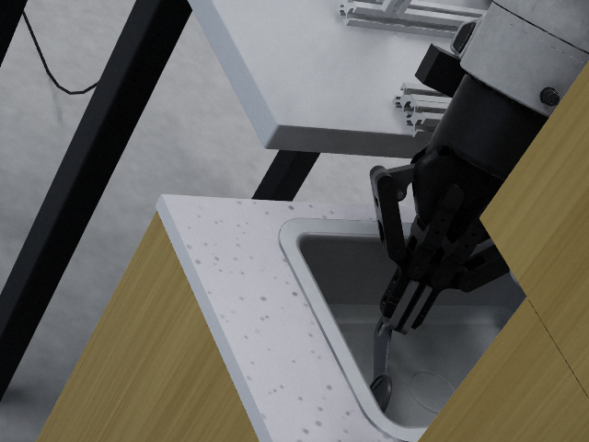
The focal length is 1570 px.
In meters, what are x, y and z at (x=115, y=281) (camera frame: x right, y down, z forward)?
(-0.211, 0.071, 1.847)

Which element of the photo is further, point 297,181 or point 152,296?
point 297,181

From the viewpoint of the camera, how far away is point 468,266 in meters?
1.057

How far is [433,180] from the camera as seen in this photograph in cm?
101.4

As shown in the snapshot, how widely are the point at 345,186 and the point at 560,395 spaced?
1502 mm

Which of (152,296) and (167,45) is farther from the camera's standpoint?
(167,45)

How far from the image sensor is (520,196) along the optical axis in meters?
0.722

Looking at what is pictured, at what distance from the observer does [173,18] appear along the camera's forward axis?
1320mm

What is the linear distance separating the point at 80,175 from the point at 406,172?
1.585 ft

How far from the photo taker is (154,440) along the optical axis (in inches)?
39.48

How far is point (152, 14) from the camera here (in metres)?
1.310

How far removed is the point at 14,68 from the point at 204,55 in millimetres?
325

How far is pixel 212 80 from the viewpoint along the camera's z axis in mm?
2238

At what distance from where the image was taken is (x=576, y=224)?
69.1 cm

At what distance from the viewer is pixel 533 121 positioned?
0.983m

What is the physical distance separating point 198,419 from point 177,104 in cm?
123.8

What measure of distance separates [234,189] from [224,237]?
1076 millimetres

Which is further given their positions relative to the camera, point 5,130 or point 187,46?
point 187,46

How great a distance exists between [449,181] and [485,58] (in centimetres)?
8.5

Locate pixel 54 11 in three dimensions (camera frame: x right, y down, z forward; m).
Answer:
(-0.335, -0.293, 2.192)

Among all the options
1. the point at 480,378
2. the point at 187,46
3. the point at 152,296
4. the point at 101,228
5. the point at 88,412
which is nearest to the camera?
the point at 480,378

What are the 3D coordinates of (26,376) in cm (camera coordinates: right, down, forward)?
(-28.7, 16.6, 167.9)

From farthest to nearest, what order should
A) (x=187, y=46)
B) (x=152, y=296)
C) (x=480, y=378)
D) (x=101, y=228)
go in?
(x=187, y=46) → (x=101, y=228) → (x=152, y=296) → (x=480, y=378)
